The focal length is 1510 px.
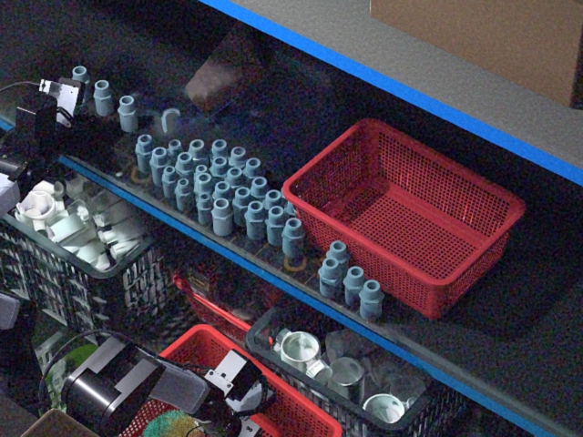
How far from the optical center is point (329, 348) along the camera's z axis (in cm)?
269.1

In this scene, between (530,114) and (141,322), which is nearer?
(530,114)

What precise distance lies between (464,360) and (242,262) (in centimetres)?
41.2

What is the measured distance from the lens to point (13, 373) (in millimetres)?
2615

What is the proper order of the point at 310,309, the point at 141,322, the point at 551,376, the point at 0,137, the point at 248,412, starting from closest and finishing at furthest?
the point at 551,376 → the point at 248,412 → the point at 310,309 → the point at 141,322 → the point at 0,137

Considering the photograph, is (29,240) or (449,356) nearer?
(449,356)

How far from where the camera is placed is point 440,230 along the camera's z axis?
2.47 meters

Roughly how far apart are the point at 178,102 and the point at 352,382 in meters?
0.59

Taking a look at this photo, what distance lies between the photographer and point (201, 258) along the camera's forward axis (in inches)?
112.60

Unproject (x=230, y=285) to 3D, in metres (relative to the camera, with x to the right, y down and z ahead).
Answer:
(-0.113, 0.123, 2.783)

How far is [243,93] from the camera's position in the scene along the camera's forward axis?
2.72 metres

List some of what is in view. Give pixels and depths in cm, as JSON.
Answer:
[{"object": "slatted crate", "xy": [112, 299], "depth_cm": 271.0}, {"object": "pipe adapter", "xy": [334, 274], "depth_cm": 234.5}, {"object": "red basket", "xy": [485, 248], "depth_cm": 228.8}, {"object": "blue-edged shelf", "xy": [361, 330], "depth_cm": 236.8}]

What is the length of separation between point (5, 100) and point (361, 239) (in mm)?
780

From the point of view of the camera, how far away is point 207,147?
2620 millimetres

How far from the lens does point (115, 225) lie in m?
2.83

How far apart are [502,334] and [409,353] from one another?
14.6cm

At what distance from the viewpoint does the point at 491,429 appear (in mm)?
2476

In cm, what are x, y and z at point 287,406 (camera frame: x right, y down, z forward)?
(-0.7, 31.3, 251.5)
